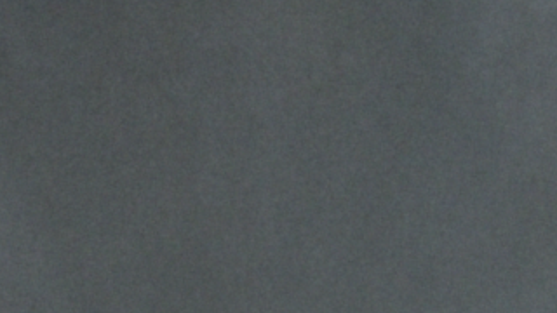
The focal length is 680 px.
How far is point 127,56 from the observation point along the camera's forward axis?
0.292 feet

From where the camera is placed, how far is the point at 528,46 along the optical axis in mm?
76

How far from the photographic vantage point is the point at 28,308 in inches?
3.52

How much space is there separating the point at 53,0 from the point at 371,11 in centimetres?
3.8

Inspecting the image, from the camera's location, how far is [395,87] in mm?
92

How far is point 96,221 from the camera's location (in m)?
0.099

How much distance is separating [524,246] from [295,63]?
0.124ft

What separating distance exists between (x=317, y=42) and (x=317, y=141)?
16 millimetres

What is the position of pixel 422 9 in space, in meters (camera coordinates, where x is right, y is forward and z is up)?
(0.017, 0.084, 0.017)

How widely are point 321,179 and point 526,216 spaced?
3.4 cm

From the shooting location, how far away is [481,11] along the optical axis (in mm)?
80

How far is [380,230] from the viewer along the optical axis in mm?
106

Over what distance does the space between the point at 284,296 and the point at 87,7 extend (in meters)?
0.065

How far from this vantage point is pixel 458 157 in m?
0.089

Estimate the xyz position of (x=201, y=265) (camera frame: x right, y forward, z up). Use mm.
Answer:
(-14, 118, -19)

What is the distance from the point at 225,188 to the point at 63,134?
2.9 cm

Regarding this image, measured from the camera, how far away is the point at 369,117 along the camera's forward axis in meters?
0.096

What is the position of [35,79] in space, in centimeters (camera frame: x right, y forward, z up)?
(-2.9, 8.2, 0.9)
